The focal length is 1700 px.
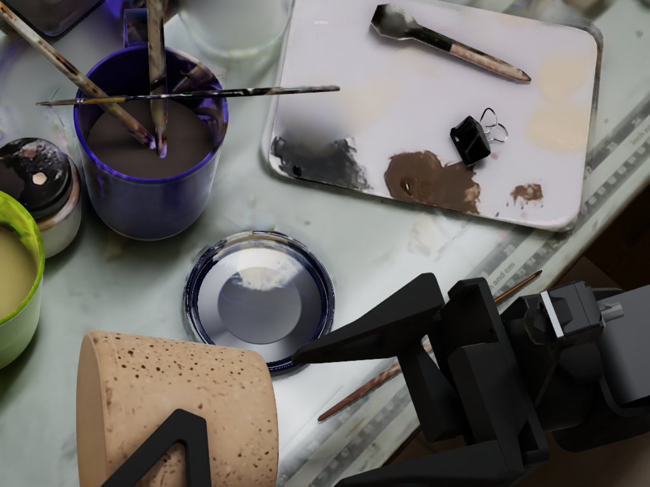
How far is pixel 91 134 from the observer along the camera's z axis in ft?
3.244

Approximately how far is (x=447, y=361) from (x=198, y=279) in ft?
0.572

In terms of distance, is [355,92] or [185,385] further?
[355,92]

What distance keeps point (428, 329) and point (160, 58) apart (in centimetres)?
22.0

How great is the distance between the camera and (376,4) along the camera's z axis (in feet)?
3.586

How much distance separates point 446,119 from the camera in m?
1.067

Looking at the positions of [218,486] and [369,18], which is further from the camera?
[369,18]

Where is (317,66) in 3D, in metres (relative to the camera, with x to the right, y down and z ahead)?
(-0.005, -0.111, 1.071)

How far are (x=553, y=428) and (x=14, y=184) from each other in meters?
0.325

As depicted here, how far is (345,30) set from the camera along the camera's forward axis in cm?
108.3

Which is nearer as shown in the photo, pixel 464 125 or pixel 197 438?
pixel 197 438

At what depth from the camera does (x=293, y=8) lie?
42.77 inches

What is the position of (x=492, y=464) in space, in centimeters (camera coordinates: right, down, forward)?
(8.1, 10.7, 82.5)

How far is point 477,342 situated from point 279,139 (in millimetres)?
230

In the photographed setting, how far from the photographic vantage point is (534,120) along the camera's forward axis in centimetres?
107.2

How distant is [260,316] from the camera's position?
1004mm

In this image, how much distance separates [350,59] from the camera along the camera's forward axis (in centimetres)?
107.6

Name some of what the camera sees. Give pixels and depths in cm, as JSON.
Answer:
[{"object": "thin reddish-brown stick", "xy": [360, 392], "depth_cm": 99.4}, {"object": "off-white stick", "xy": [34, 36], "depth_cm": 90.3}, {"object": "black binder clip", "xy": [472, 130], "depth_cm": 105.0}]
